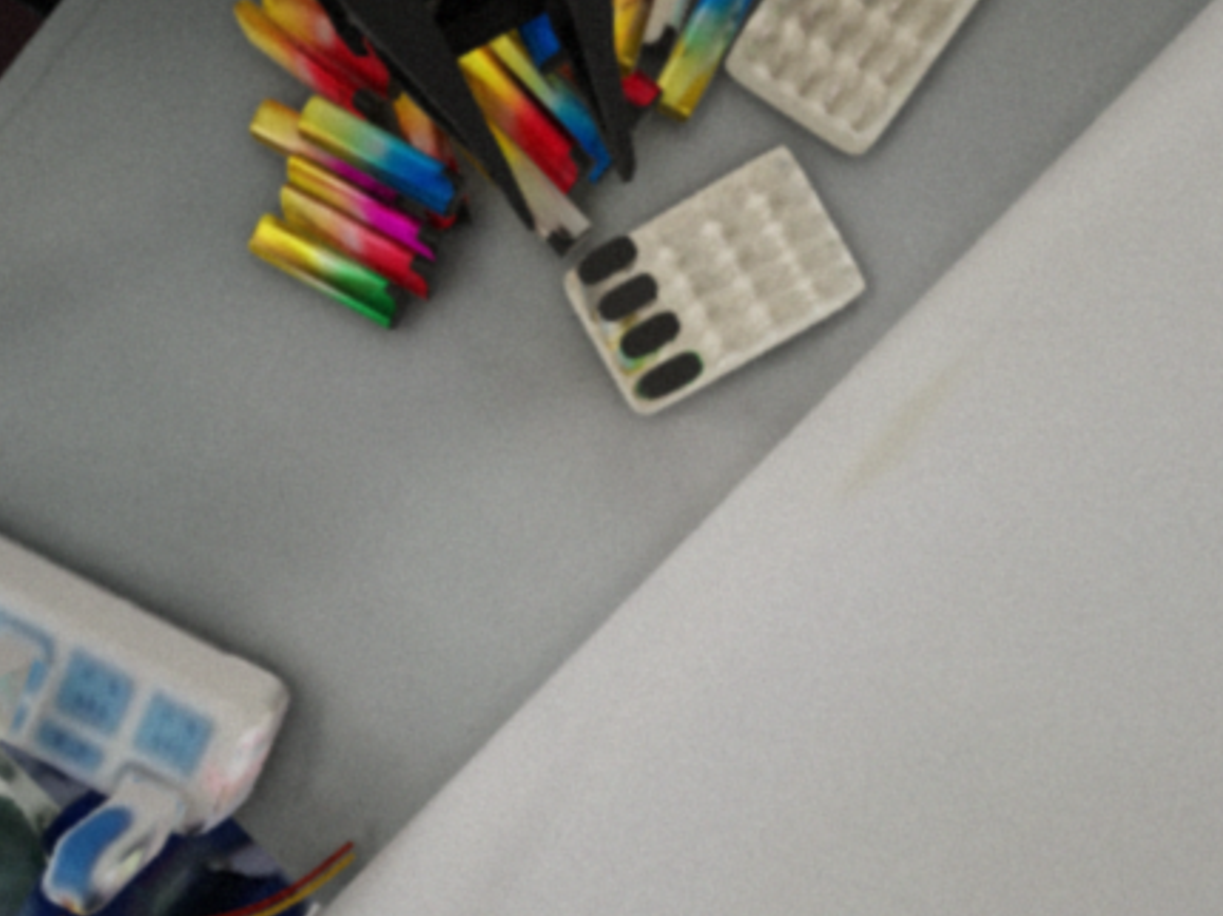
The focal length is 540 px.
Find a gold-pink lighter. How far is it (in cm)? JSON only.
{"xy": [302, 174], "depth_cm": 24.6}
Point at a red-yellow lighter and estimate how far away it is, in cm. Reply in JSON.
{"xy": [300, 55], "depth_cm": 24.1}
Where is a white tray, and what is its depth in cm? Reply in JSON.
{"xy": [826, 7], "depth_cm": 24.0}
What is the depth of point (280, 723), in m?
0.269
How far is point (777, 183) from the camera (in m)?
0.244
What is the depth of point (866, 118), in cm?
24.0
